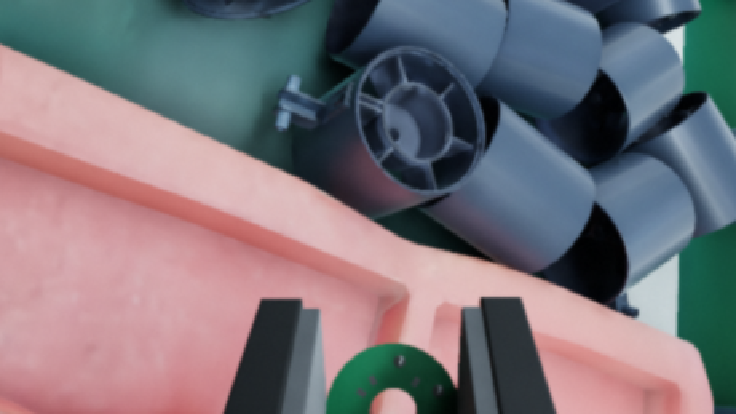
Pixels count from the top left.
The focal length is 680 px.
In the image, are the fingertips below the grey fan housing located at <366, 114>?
Yes.
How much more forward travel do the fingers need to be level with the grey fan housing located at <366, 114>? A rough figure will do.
Something like 13 centimeters.
